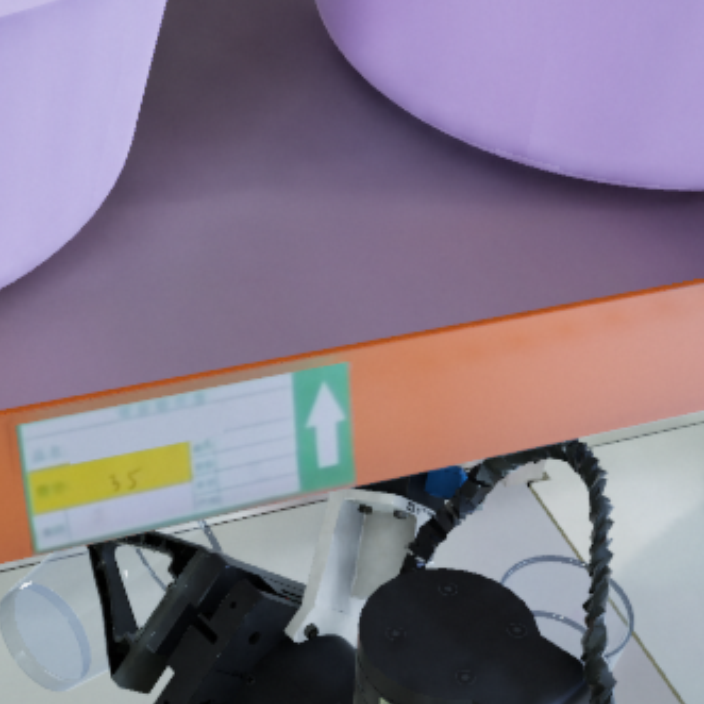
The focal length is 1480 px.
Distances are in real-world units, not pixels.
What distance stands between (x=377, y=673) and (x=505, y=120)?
185mm

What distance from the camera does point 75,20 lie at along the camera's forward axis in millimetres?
365

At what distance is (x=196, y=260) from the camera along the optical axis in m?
0.46

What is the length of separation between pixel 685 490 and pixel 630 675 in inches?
6.70

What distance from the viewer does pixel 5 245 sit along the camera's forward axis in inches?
15.90

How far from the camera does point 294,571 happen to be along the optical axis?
2.956 feet

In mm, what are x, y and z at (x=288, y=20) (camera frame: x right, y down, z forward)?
(-25, -131, 587)

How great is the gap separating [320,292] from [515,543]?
520 millimetres

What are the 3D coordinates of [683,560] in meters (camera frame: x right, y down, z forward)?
(0.208, 0.132, 0.953)

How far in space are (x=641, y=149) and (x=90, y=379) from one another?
199mm

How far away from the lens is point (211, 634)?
552 millimetres

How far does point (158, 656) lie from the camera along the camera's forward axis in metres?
0.56

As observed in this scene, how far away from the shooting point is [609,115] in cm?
48.3

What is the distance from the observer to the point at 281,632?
55.2 centimetres

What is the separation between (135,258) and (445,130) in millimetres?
127

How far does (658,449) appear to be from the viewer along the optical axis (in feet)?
3.38

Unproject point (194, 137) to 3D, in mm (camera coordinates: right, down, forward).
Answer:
(-55, -75, 514)
